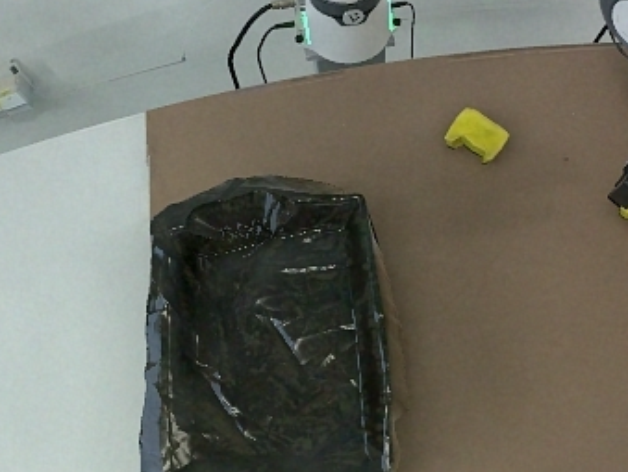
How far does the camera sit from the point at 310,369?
23.29 inches

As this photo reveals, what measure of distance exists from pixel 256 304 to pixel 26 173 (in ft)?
1.588

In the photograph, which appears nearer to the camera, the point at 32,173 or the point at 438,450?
the point at 438,450

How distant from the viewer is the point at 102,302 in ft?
2.390

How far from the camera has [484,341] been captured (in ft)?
2.167

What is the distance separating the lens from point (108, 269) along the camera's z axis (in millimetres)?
745

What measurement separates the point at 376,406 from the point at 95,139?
59.3 cm

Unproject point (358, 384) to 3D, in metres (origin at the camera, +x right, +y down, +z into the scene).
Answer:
(0.049, 0.158, 0.577)

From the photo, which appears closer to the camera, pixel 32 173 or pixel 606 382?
pixel 606 382

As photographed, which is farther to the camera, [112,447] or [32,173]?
[32,173]

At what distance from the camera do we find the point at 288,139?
0.782 metres

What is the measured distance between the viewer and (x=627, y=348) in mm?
637

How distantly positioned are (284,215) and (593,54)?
0.579 metres

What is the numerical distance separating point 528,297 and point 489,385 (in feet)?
0.411

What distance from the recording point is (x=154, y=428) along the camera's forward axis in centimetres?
55.2

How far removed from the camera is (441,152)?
0.753m

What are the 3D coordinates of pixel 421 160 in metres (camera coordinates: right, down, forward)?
(0.148, -0.105, 0.752)
